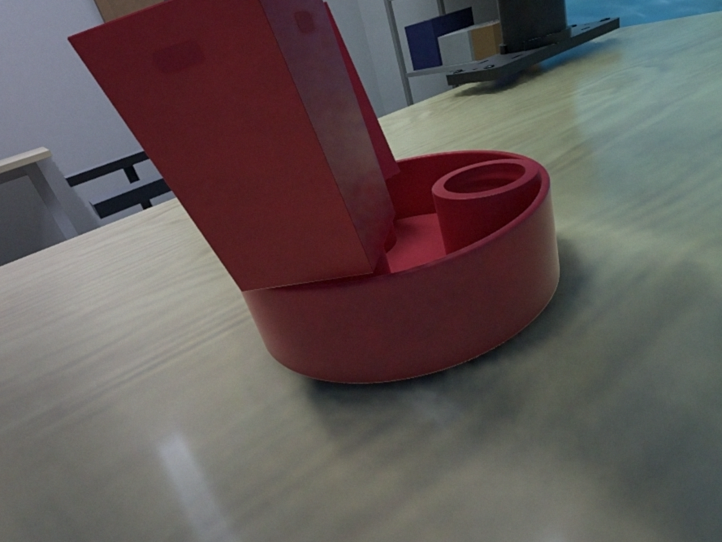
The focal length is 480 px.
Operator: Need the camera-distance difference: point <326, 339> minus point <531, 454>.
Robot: Point <326, 339> is farther by 2.8 centimetres.
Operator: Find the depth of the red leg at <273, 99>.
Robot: 8.4 centimetres.
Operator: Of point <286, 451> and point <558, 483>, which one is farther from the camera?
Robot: point <286, 451>
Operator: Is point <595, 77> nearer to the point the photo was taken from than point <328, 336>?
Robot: no
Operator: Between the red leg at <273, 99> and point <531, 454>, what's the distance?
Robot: ~8.1 centimetres
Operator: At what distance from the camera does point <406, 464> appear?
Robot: It's 9.9 centimetres away.
